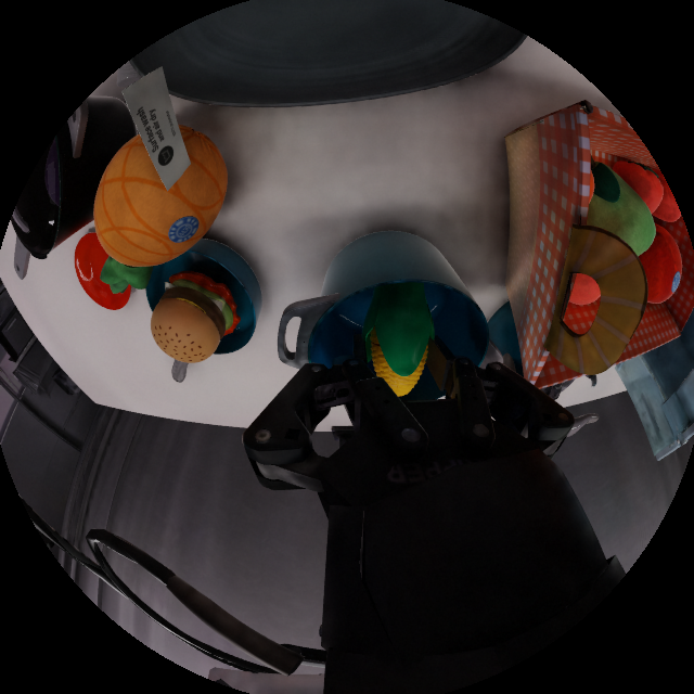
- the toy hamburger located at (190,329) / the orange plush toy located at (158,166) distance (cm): 11.5
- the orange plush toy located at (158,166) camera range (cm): 6.4
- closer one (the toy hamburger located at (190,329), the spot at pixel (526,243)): spot at pixel (526,243)
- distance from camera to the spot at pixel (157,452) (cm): 85.2
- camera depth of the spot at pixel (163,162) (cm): 6.5
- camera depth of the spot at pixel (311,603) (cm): 44.5
